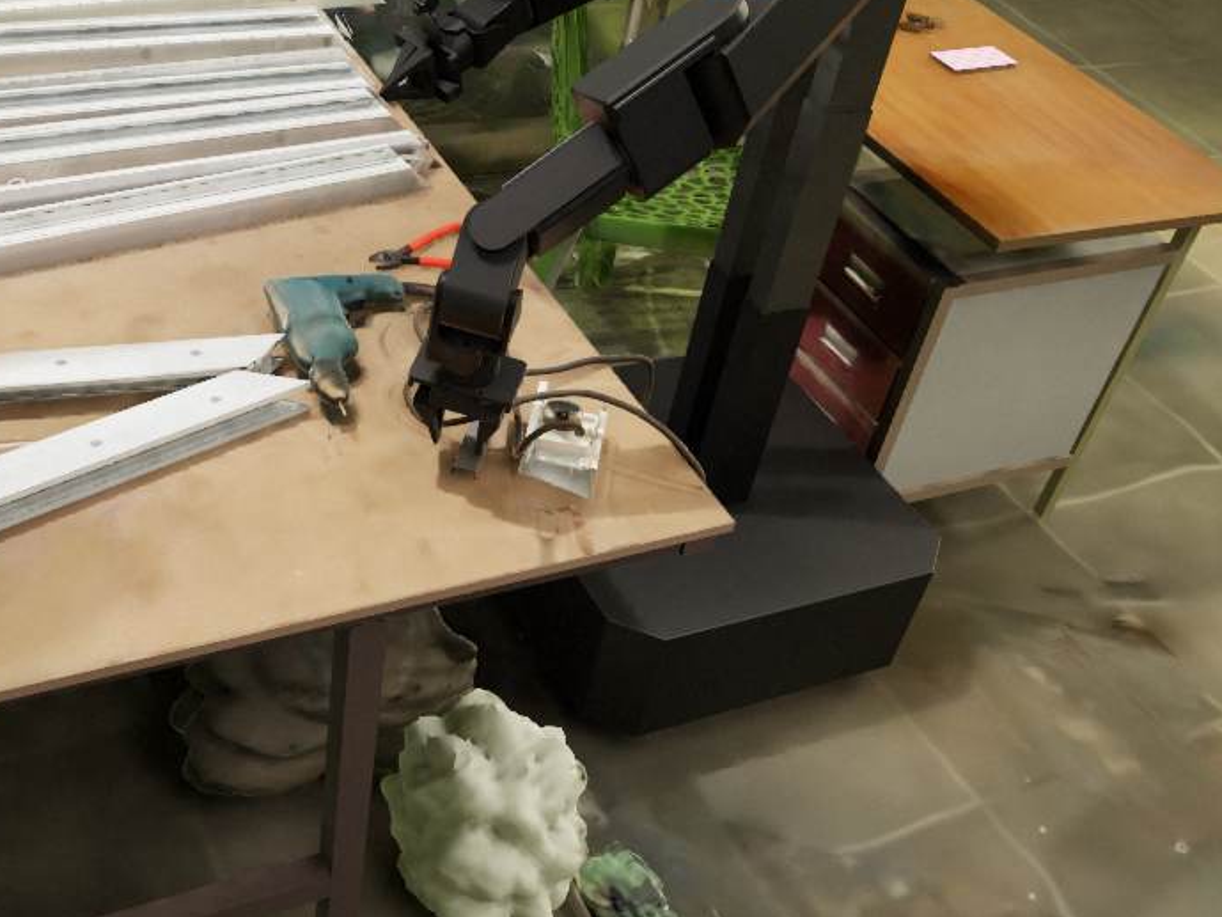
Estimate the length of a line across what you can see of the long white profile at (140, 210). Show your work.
True size ~ 6.3 cm
Endpoints: (136, 188), (148, 246)
Size in the image = sqrt((148 - 136)**2 + (246 - 188)**2) = 59 px
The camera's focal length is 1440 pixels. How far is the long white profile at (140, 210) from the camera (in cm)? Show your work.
Distance from the camera = focal length * true size / size in the image = 1440 * 6.3 / 59 = 153.8 cm
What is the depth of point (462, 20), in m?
1.980
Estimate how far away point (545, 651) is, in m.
2.238
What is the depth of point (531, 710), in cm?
223.5
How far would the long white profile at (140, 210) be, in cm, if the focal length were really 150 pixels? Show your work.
Distance from the camera = focal length * true size / size in the image = 150 * 6.3 / 59 = 16.0 cm
